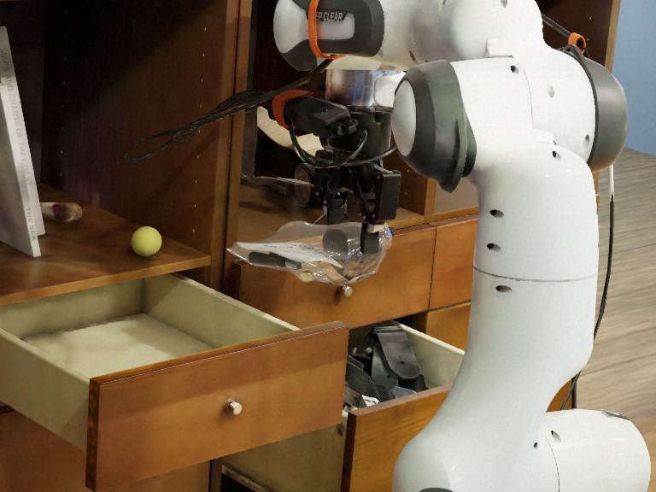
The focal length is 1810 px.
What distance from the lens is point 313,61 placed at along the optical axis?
1.973 m

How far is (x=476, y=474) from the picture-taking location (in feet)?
5.128

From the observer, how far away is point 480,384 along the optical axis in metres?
1.585

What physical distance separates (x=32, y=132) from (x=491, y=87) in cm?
103.2

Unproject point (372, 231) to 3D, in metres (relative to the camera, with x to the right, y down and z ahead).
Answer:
(0.053, -0.016, 2.121)

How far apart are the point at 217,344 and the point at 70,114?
42.3 cm

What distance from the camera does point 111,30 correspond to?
233.9cm

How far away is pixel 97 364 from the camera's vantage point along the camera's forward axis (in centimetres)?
214.6

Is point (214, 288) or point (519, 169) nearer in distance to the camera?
point (519, 169)

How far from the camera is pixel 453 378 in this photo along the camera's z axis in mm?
2460

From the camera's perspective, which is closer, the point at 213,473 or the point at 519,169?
the point at 519,169

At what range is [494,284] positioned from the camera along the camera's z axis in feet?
5.165

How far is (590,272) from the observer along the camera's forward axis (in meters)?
1.578

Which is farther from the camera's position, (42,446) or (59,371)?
(42,446)

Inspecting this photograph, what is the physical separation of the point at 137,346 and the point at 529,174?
2.611ft

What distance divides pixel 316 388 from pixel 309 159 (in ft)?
0.884

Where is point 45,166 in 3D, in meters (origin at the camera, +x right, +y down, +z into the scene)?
(-0.389, -0.109, 2.499)
